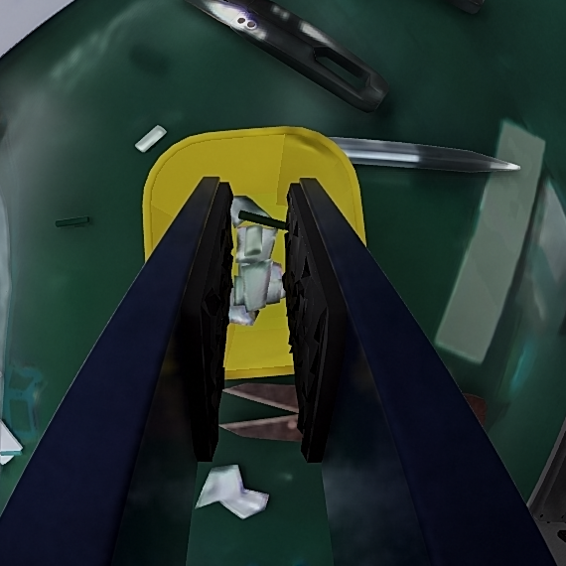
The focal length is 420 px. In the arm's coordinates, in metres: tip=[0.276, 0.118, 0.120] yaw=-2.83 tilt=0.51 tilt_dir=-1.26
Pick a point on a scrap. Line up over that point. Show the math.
Scrap: pixel (257, 298)
Where the gripper would land: (256, 254)
Error right in the picture ~ 0.000 m
Error up in the picture ~ -0.015 m
Picture right, in the arm's axes = (cos(yaw), sin(yaw)) = (cos(-2.83), sin(-2.83)) = (-0.952, -0.307)
Picture up, in the arm's axes = (-sin(yaw), cos(yaw)) = (0.307, -0.952)
Move = error right * picture right + error up * picture up = 0.000 * (-0.952, -0.307) + (-0.015) * (0.307, -0.952) = (-0.005, 0.014) m
Goal = tip + move = (0.276, 0.118) + (-0.005, 0.014) = (0.271, 0.132) m
Distance to move = sqrt((-0.005)**2 + 0.014**2) = 0.015 m
Lined up already (within 0.02 m)? 0.015 < 0.02, so yes
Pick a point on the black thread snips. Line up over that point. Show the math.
Black thread snips: pixel (297, 41)
Where the gripper would land: (256, 254)
Error right in the picture ~ 0.015 m
Error up in the picture ~ 0.086 m
Picture right, in the arm's axes = (cos(yaw), sin(yaw)) = (cos(-2.83), sin(-2.83)) = (-0.952, -0.307)
Picture up, in the arm's axes = (-sin(yaw), cos(yaw)) = (0.307, -0.952)
Move = error right * picture right + error up * picture up = 0.015 * (-0.952, -0.307) + 0.086 * (0.307, -0.952) = (0.012, -0.086) m
Goal = tip + move = (0.276, 0.118) + (0.012, -0.086) = (0.288, 0.032) m
Distance to move = sqrt(0.012**2 + (-0.086)**2) = 0.087 m
Lined up already (within 0.02 m)? 0.087 >= 0.02, so no
